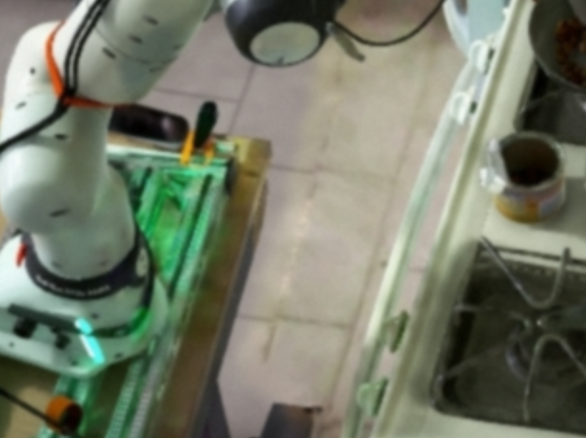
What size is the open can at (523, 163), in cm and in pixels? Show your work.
Real size: about 10.5 cm
Endpoints: (523, 131), (523, 224)
Size in pixels = 224 - 131 = 93 px
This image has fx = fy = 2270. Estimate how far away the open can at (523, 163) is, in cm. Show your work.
Distance = focal length * real size / size in pixels = 2270 * 10.5 / 93 = 256.3 cm
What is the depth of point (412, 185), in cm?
376.1
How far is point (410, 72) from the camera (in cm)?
392.7
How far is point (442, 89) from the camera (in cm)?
390.0
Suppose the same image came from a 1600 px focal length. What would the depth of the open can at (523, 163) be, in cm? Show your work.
Distance = focal length * real size / size in pixels = 1600 * 10.5 / 93 = 180.6 cm
